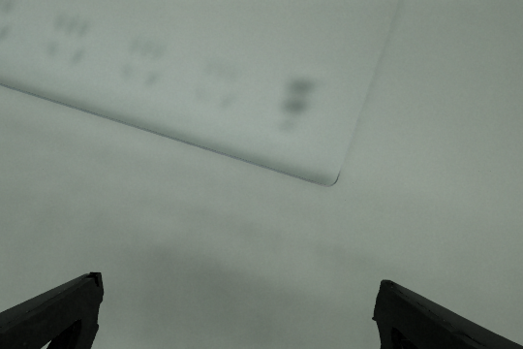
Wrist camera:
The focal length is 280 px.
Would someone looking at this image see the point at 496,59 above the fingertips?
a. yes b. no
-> a
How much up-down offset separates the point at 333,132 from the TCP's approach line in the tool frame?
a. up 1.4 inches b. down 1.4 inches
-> a
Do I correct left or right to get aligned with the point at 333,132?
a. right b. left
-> a
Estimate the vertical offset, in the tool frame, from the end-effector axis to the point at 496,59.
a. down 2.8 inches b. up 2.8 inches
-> b
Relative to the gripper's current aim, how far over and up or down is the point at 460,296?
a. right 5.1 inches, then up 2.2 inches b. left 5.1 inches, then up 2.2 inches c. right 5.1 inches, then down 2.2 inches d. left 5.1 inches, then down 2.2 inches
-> c
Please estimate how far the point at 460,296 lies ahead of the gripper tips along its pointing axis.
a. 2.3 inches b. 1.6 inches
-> a
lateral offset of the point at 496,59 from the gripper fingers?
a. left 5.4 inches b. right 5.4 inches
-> b
